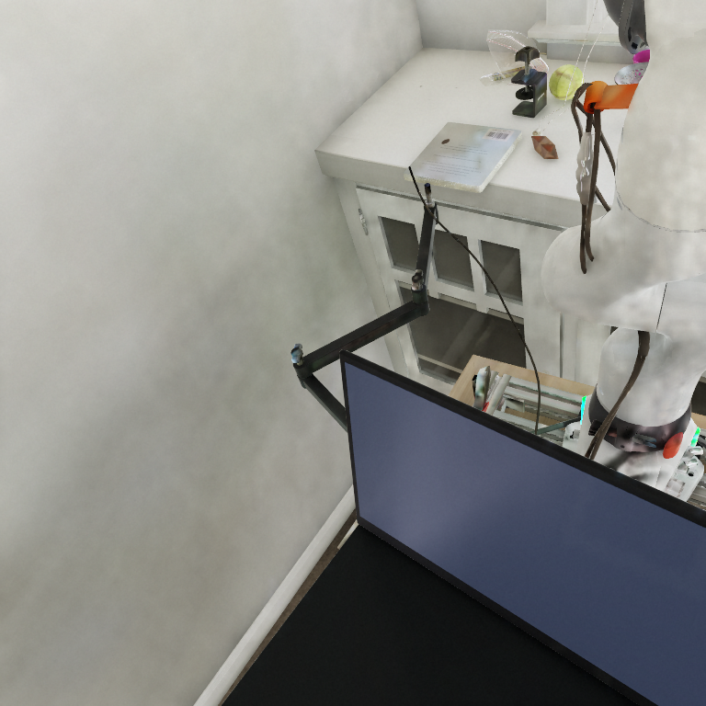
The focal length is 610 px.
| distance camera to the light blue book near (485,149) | 1134 mm. |
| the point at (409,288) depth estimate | 1536 mm. |
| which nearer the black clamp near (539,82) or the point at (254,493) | The black clamp near (539,82). |
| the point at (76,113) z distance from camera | 884 mm. |
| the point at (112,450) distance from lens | 1120 mm. |
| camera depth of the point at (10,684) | 1096 mm. |
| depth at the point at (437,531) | 591 mm. |
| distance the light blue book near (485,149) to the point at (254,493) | 956 mm. |
